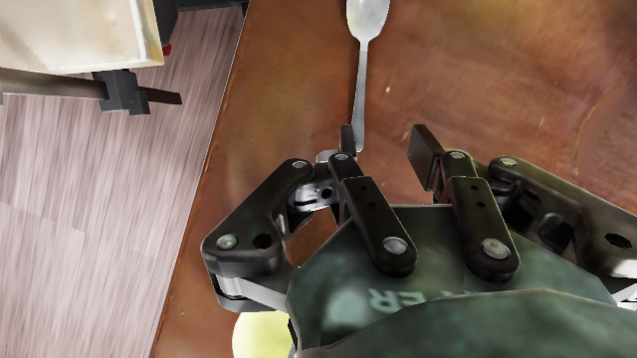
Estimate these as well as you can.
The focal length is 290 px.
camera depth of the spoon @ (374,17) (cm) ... 21
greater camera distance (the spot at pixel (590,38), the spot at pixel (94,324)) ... spot at pixel (94,324)
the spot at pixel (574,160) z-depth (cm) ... 24
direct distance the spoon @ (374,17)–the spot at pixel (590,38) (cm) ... 16
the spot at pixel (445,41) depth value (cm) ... 22
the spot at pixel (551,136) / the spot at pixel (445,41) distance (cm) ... 12
